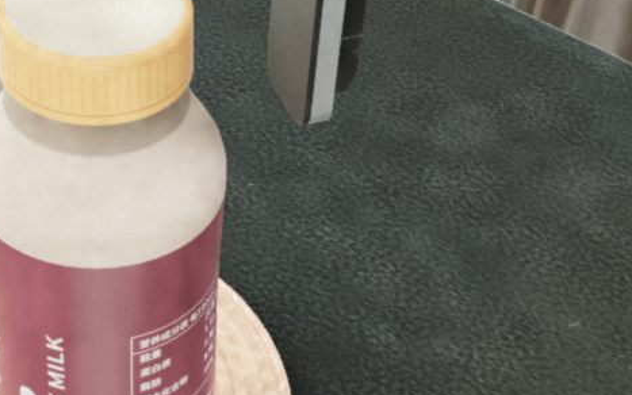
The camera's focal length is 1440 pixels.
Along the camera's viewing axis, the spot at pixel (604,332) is 46.4 cm out.
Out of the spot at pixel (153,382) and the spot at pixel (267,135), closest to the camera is the spot at pixel (153,382).
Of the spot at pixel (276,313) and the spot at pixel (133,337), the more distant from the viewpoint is the spot at pixel (276,313).
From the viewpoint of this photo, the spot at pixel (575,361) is 45.3 cm away.
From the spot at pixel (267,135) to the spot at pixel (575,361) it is 14.0 cm.
